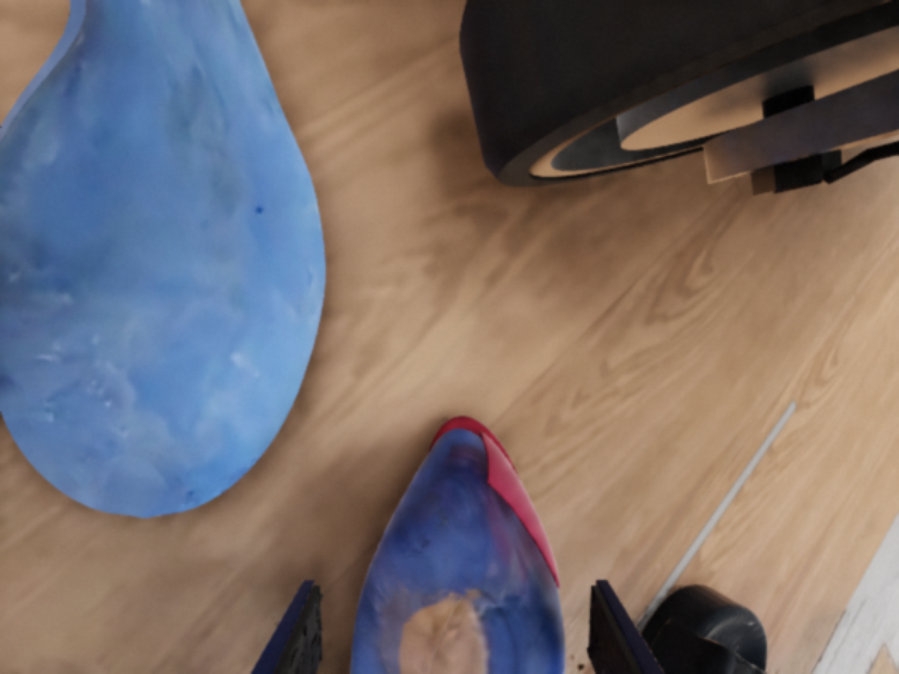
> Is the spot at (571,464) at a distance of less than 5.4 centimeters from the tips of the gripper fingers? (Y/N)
N.
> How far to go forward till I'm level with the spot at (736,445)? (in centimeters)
15.7 centimeters.
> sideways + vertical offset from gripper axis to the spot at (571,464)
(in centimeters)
6.3 centimeters to the right, 1.4 centimeters up.
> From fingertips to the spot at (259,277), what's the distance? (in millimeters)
131 millimeters.
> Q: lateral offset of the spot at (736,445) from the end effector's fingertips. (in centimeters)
19.4 centimeters to the right.
